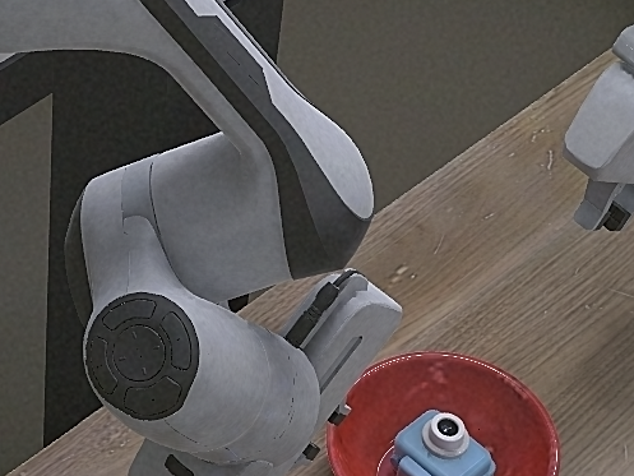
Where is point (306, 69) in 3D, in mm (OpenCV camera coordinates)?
(-13, -221, 3316)

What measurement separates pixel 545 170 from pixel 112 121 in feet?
1.35

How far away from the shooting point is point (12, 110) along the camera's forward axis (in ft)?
10.49

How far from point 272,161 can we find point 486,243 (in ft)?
1.88

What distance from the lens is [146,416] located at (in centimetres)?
142.2

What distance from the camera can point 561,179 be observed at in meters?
2.04

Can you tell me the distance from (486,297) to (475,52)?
4.767 feet

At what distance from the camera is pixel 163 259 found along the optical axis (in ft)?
4.79

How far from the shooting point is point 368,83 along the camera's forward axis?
130.32 inches

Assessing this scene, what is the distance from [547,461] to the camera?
179.4cm

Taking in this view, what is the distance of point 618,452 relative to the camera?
186.1cm

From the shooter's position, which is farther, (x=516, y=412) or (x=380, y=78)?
(x=380, y=78)

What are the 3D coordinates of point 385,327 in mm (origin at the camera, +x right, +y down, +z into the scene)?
(44, 57, 1617)

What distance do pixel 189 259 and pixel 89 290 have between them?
0.211ft

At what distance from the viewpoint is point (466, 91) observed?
130.63 inches

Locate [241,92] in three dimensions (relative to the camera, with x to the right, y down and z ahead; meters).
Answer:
(-0.042, -0.081, 1.406)

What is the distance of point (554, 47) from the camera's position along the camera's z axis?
11.113ft

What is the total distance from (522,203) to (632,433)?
0.23m

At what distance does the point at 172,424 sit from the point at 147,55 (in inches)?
8.24
